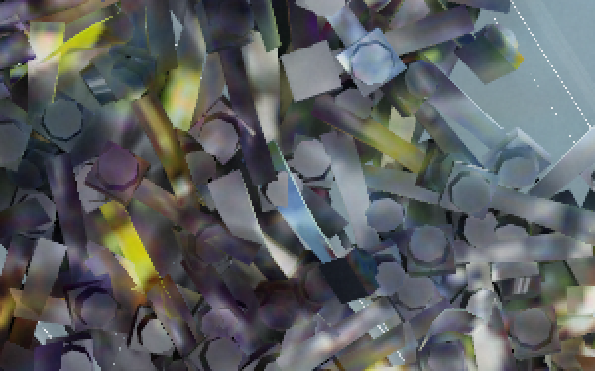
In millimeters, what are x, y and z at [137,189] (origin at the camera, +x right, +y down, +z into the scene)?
(-25, 1, 202)

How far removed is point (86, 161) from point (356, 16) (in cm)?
4.8

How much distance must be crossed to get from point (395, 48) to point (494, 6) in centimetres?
1.7

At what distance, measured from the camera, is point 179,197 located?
0.203m

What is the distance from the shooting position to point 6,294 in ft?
0.676

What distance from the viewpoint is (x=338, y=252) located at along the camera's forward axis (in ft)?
0.683

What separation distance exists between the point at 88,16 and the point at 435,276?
70 millimetres

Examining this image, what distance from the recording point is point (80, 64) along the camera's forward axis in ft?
0.671

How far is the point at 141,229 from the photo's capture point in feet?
0.697

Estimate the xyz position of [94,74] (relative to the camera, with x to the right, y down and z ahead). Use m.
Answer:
(-0.031, -0.017, 0.199)

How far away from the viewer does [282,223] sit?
0.703 feet

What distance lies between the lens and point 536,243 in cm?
20.9

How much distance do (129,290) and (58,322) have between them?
0.041 feet

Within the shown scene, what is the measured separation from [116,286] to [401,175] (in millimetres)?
49

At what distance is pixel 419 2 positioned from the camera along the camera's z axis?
19.9 cm

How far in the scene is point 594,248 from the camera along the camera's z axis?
0.209 metres

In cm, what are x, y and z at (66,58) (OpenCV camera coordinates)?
(-3.6, -2.0, 20.5)
